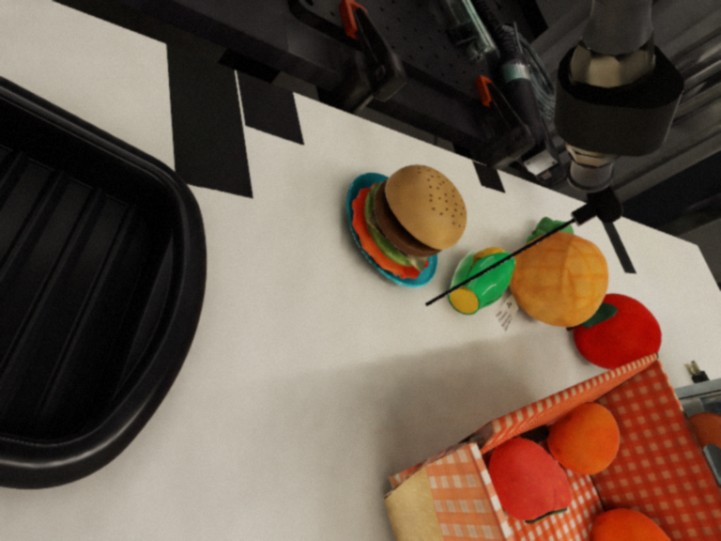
> Give me the depth of the red fruit at (x=531, y=482).
308 millimetres.
> Give me the depth of pixel (x=177, y=409).
233 millimetres.
> Give me the depth of the toy burger at (x=437, y=222).
326 millimetres.
> Give me the depth of pixel (x=12, y=100).
207 millimetres.
> Give me the depth of the orange fruit at (x=596, y=432).
363 millimetres.
> Give me the depth of pixel (x=53, y=304).
213 millimetres.
> Pixel (x=353, y=300) nearer to the lens than pixel (x=95, y=280)?
Nope.
> Where along the depth axis is pixel (x=341, y=320), counting from the camera?
323 millimetres.
